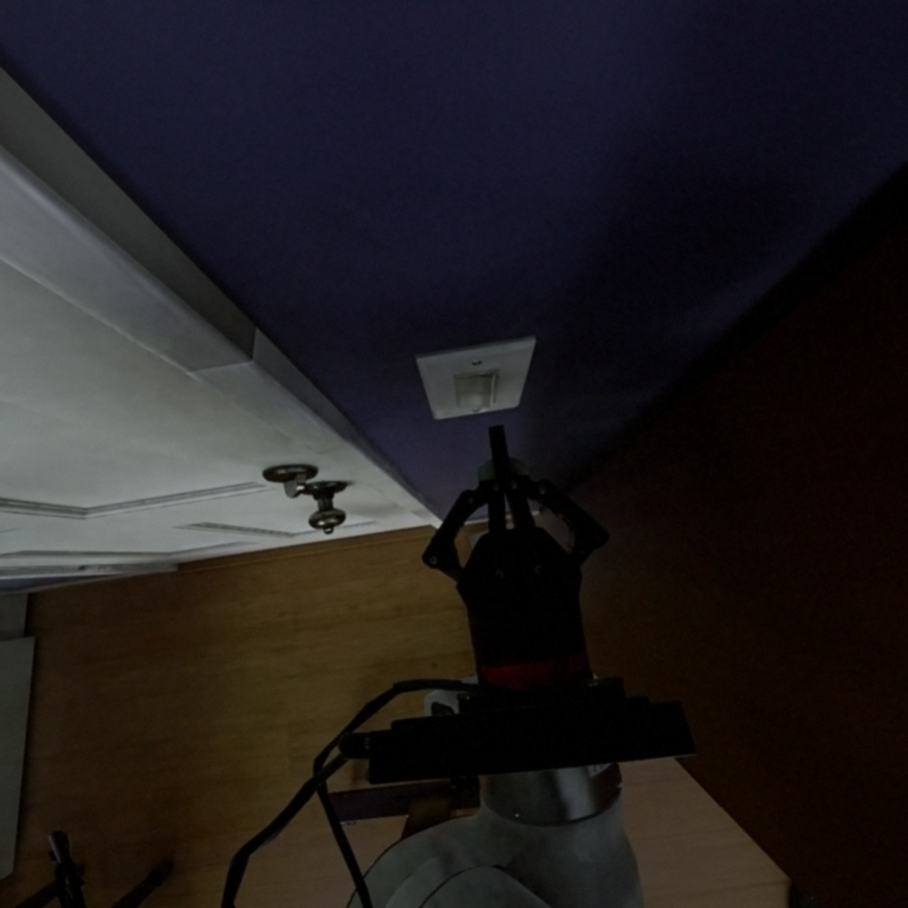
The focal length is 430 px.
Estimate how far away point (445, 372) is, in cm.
30.3
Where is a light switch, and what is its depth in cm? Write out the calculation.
Position in the image: (439, 381)
Opposite edges: (424, 387), (527, 370)
Apparent size = √((527 - 424)² + (387 - 370)²) = 104 px
Real size ≈ 7.7 cm
Distance = focal length · real size / apparent size = 430 · 7.7 / 104 = 31.8 cm
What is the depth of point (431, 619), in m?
1.438
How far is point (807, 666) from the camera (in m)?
0.280
